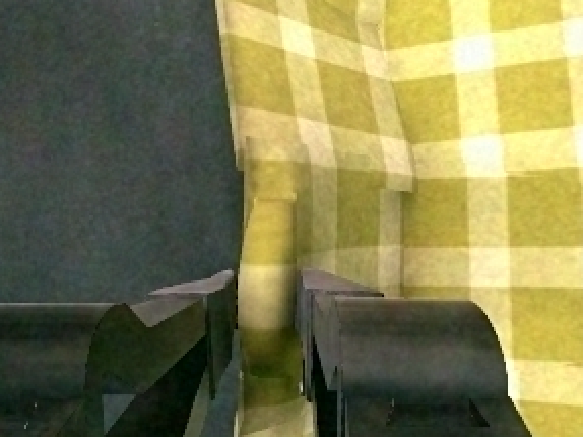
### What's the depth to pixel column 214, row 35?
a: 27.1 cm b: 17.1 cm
a

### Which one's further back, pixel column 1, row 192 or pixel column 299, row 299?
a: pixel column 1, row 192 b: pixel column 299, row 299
a

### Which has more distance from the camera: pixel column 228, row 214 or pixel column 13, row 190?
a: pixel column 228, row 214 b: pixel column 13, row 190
b

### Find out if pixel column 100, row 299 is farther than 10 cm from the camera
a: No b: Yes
b

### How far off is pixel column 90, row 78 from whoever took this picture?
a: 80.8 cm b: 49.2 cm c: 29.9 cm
c

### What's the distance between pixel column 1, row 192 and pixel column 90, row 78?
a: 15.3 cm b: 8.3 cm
b

